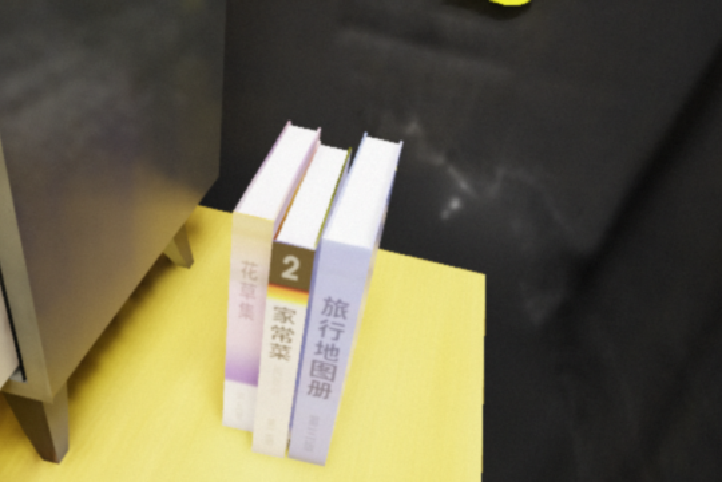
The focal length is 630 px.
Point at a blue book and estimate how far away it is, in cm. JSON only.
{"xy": [361, 185], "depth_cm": 45.6}
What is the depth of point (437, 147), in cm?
87.9
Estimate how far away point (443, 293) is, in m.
0.744
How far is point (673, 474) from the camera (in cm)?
84.4
